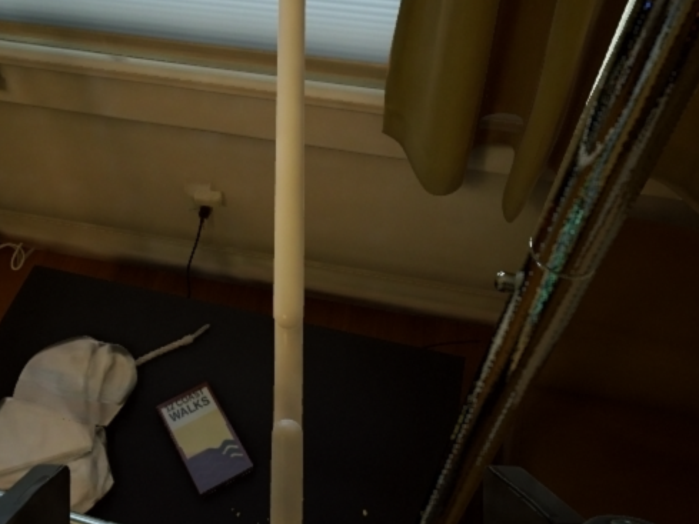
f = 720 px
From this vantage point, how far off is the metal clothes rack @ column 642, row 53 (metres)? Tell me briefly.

Maybe 0.19 m.

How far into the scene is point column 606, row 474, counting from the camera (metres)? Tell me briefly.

Its depth is about 1.27 m.

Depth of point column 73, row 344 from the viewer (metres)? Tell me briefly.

1.28 m or so.

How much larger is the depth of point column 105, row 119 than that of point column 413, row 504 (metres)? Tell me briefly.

Looks like 0.40 m.

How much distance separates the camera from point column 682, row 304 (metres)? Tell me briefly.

Around 1.17 m.

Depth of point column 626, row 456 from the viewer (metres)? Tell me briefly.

About 1.30 m.

